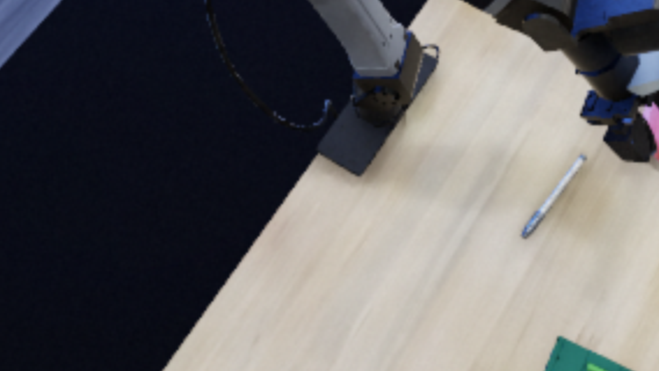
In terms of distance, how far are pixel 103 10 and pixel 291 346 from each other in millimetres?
1517

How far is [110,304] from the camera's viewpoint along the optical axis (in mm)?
1958

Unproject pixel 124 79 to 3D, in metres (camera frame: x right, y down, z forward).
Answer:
(-0.537, -0.278, 2.161)

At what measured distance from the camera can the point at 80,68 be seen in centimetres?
218.1

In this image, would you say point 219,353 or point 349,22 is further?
point 219,353

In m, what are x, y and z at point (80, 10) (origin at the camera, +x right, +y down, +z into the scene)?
(-0.678, -0.479, 2.243)

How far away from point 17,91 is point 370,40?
154.3cm

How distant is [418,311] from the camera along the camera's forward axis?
1.01 m

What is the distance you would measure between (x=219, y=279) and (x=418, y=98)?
1.00m

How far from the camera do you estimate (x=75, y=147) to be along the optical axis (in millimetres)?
2103

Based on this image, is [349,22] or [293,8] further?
[293,8]

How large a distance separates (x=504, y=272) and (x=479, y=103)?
235 millimetres

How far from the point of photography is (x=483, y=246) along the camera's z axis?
102.9 centimetres

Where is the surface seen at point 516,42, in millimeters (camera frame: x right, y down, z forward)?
(262, -200, 1124)

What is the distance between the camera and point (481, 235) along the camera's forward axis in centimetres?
103.4

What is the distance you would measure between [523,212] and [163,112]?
1293 mm

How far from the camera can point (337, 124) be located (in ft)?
3.54

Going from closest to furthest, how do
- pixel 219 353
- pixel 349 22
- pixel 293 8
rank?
pixel 349 22
pixel 219 353
pixel 293 8

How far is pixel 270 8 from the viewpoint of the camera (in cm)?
220.7

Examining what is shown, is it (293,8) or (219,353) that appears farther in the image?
(293,8)

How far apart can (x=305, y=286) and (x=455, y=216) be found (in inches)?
8.31

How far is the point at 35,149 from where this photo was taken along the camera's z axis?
210.9 centimetres

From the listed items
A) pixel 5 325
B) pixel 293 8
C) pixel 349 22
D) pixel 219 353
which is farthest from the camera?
pixel 293 8
